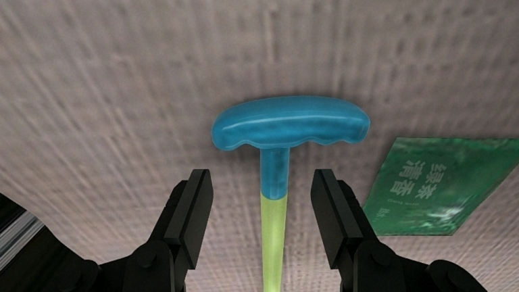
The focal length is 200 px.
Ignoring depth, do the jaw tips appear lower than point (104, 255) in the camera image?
no
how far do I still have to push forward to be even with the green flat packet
2.6 centimetres
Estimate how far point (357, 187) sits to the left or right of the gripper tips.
right 6.9 centimetres
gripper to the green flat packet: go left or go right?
right
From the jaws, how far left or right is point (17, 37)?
left 10.7 centimetres
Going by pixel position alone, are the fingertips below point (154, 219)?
no
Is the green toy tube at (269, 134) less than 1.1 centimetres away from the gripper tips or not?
no
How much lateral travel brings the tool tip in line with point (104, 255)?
left 14.9 centimetres
